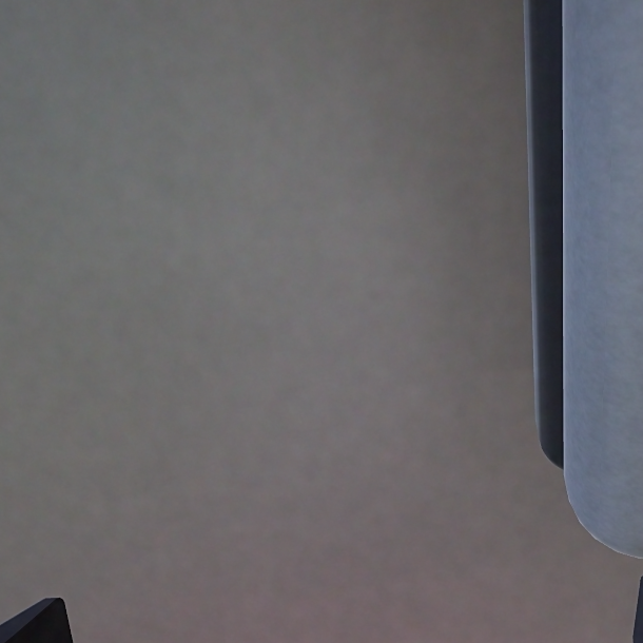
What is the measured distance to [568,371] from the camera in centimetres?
35.1

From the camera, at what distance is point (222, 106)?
1.564ft

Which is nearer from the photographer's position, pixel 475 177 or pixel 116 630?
pixel 475 177

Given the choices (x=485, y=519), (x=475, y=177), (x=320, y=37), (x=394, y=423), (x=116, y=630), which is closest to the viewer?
(x=320, y=37)

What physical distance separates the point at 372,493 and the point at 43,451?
1.018 feet

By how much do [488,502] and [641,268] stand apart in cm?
38.2

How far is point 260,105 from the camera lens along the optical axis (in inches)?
18.61

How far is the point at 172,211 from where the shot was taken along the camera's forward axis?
1.706 ft

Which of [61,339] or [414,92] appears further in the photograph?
[61,339]

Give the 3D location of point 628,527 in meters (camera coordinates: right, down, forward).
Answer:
(0.156, 0.104, 0.354)

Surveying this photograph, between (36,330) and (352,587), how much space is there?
390 millimetres

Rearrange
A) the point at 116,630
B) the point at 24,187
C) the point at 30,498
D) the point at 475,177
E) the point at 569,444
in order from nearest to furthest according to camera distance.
1. the point at 569,444
2. the point at 475,177
3. the point at 24,187
4. the point at 30,498
5. the point at 116,630

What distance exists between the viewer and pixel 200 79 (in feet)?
1.54

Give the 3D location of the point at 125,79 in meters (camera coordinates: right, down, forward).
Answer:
(-0.129, -0.160, 0.476)

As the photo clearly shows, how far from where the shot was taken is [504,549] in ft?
2.12

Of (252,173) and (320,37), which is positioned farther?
(252,173)

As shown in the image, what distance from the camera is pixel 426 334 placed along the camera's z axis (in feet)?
1.78

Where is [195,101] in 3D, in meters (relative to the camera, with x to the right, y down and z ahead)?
(-0.084, -0.146, 0.477)

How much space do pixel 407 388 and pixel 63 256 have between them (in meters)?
0.29

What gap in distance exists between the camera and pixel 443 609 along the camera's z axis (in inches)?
27.59

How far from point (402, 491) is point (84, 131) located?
392mm

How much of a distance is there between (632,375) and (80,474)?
529 mm

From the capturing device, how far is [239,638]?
2.523 ft
